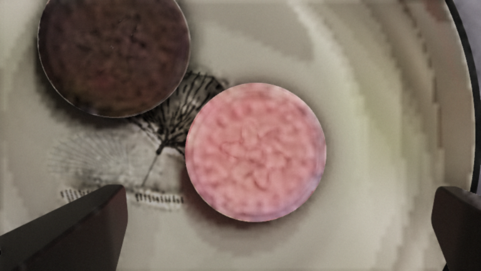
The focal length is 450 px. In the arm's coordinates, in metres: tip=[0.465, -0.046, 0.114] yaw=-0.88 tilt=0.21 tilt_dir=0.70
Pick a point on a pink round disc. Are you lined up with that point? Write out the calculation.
Pink round disc: pixel (261, 148)
Going straight down, the gripper lands at: (271, 172)
Offset right in the image: about -0.003 m
Offset up in the image: about 0.008 m
Image right, in the arm's axes = (cos(yaw), sin(yaw)) = (cos(-0.88), sin(-0.88)) = (0.637, -0.771)
Image up, in the arm's axes = (-sin(yaw), cos(yaw)) = (0.771, 0.637)
Move = offset right * image right + offset up * image up = -0.003 * (0.637, -0.771) + 0.008 * (0.771, 0.637) = (0.004, 0.007) m
New position = tip + move = (0.465, -0.046) + (0.004, 0.007) = (0.469, -0.039) m
Length of the move = sqrt(0.004^2 + 0.007^2) = 0.008 m
Lined up (within 0.02 m)? 0.008 < 0.02, so yes
